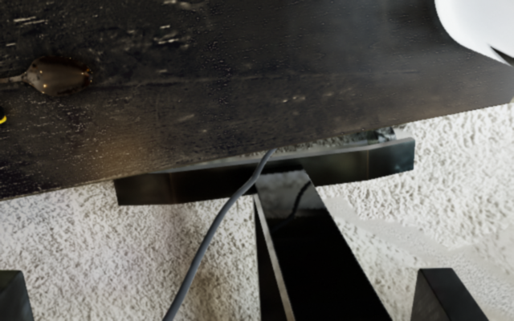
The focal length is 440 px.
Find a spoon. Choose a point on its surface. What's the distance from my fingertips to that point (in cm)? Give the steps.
Where the fingertips would meet: at (226, 260), depth ≈ 11.4 cm
Spoon: at (59, 73), depth ≈ 48.7 cm
Forward = object depth − fingertip depth = 48.7 − 11.4 = 37.3 cm
Right of the fingertips ≈ -21.0 cm
Down from the fingertips ≈ -12.1 cm
Distance = √(forward² + right² + down²) = √(37.3² + (-21.0)² + (-12.1)²) = 44.5 cm
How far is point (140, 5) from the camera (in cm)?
47.5
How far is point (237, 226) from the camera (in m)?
1.05
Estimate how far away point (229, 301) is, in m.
1.13
